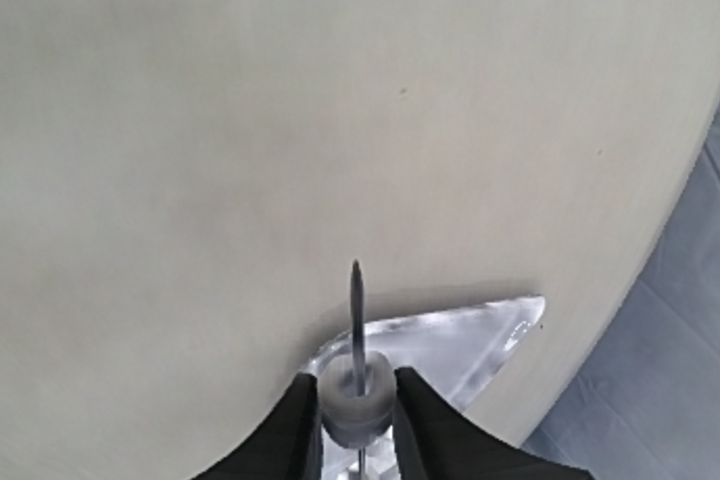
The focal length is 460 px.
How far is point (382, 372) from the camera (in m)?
0.098
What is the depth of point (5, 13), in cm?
7.5
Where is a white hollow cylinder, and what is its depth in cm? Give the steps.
Location: (368, 410)
Opposite edges: (319, 400), (394, 400)
Size in pixels = 394 - 319 = 75 px
Real size ≈ 1.6 cm
Depth = focal length × real size / size in pixels = 460 × 1.6 / 75 = 9.8 cm
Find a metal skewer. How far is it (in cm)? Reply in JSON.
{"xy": [355, 309], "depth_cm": 8.0}
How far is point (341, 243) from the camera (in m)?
0.170
